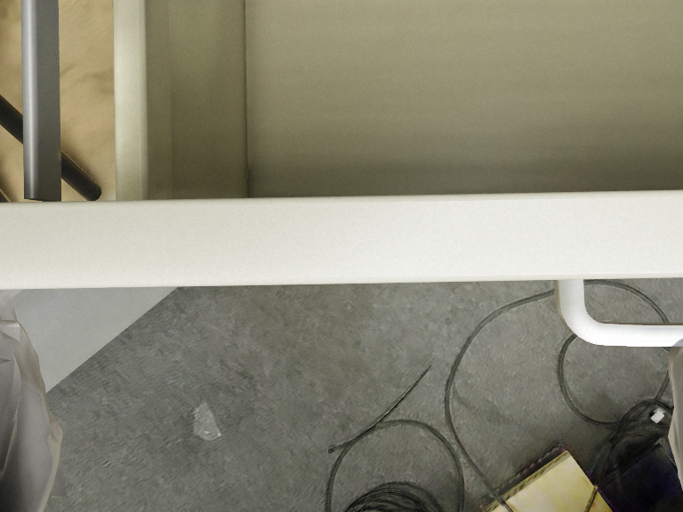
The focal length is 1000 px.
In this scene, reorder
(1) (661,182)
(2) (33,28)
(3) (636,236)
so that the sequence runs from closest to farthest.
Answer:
(3) (636,236), (2) (33,28), (1) (661,182)

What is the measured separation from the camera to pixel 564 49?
401 millimetres

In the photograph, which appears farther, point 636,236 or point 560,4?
point 560,4

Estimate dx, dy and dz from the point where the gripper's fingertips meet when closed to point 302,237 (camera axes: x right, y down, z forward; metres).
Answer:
(-0.008, -0.007, -0.033)

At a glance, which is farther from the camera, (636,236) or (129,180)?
(129,180)

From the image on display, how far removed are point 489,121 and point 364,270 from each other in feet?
0.984

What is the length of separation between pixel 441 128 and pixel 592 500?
1.017 metres

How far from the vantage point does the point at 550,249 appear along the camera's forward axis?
11.3 centimetres

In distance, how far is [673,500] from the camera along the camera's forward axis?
4.680 feet

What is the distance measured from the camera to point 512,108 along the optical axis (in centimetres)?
40.3

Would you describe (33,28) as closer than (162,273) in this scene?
No

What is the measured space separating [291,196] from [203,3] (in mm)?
108

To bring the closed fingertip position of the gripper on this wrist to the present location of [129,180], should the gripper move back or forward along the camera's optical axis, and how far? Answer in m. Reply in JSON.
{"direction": "forward", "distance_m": 0.092}

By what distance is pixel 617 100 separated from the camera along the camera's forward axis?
40.0 centimetres

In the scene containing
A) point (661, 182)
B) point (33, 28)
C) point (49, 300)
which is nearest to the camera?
point (33, 28)

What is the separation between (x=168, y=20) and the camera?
26.4 centimetres

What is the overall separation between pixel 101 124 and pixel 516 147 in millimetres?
252

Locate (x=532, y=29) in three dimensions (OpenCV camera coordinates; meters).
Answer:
(0.077, -0.092, 0.402)

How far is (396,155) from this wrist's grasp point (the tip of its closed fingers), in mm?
263

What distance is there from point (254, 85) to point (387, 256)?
12.01 inches

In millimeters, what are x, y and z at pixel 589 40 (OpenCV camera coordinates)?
(100, -87, 401)

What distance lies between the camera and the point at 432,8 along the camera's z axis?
40.4cm

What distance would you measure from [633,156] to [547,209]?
0.304m

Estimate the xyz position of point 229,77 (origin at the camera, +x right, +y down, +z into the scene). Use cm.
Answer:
(-4.1, -6.5, 36.9)

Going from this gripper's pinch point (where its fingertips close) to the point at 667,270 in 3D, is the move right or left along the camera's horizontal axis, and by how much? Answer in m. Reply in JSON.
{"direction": "right", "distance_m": 0.033}

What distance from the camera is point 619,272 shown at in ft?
0.370

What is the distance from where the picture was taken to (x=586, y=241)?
113mm
